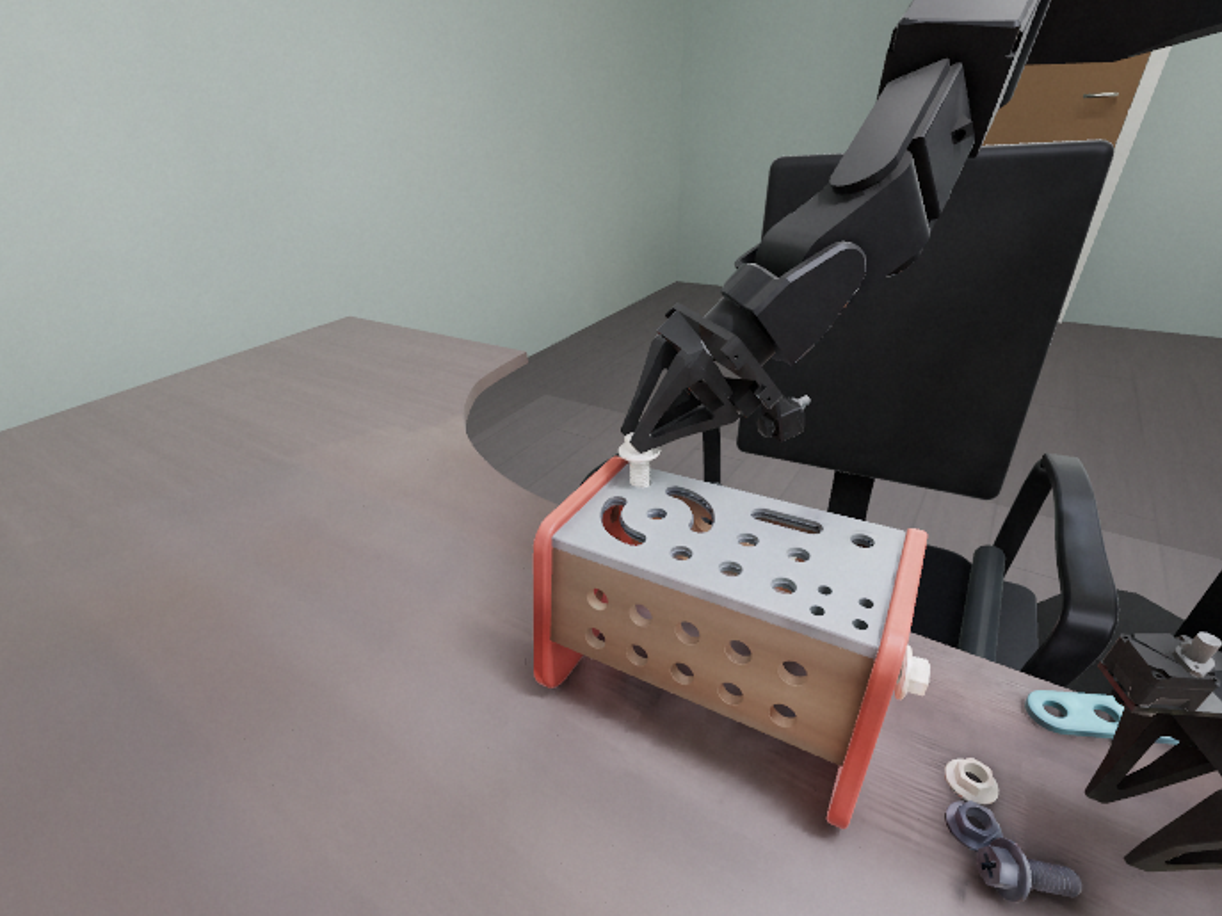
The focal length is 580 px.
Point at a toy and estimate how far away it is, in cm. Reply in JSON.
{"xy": [844, 696], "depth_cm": 34.0}
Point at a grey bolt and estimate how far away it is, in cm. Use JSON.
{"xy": [1007, 865], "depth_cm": 33.8}
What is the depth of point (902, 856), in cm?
37.1
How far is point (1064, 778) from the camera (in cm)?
40.6
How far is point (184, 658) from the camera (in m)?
0.547
